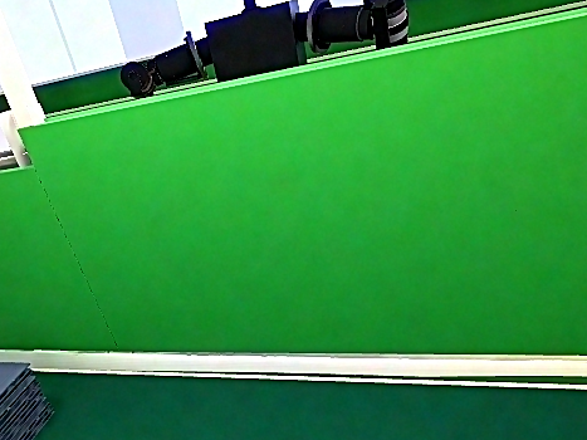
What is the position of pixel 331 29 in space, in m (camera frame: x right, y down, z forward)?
(0.099, -0.580, 1.470)

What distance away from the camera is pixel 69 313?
0.965m

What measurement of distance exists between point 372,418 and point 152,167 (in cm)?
57.0

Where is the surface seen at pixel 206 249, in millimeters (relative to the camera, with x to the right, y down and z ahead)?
(-166, 56, 825)

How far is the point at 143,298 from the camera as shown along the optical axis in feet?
2.972

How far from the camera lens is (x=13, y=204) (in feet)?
2.793

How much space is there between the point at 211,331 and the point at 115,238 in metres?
0.270

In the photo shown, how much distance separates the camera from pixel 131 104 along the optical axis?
74.1 centimetres

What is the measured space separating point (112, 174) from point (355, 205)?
0.422m

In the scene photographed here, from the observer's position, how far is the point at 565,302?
76.2 cm

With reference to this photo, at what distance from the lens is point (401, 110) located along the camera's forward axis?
2.188 feet

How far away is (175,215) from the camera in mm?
803

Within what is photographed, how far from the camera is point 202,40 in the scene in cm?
159.0

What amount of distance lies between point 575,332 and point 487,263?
0.615 feet

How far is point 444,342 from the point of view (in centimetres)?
83.4

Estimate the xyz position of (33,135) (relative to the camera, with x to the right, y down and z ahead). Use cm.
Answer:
(-46.8, -15.0, 77.3)

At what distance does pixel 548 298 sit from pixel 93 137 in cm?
78.1

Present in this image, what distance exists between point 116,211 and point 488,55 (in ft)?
2.076
